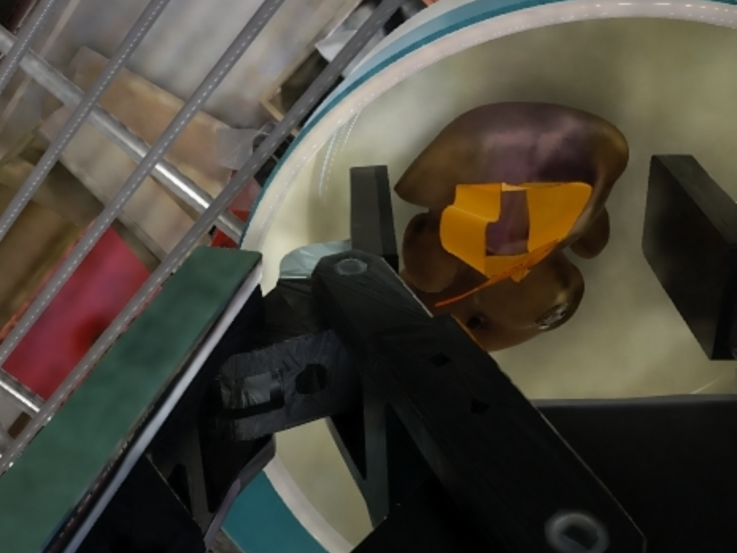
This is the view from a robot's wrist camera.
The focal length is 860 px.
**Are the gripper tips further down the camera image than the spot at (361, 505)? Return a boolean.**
False

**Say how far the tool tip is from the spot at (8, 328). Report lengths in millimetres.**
312

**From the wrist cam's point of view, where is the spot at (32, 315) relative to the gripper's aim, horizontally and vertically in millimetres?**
left 117 / down 54

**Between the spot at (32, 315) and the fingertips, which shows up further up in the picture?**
The fingertips

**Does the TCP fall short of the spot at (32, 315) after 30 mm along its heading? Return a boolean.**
True

